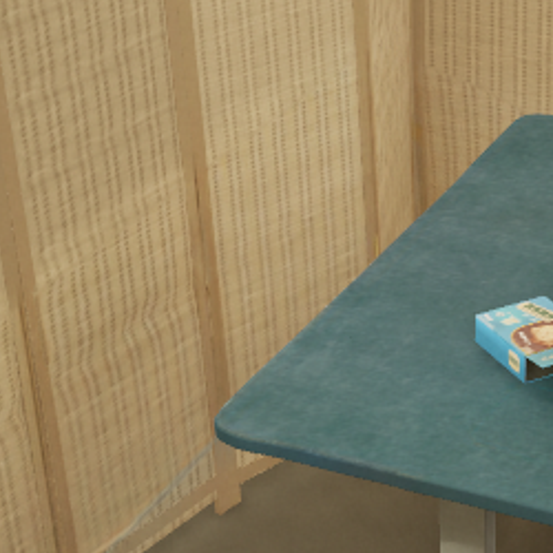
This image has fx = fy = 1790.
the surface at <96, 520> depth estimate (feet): 12.0
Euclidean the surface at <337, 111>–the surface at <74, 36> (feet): 2.5
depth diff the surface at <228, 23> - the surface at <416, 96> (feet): -2.9
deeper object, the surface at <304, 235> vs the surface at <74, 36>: surface at <304, 235>
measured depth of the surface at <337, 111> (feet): 12.6
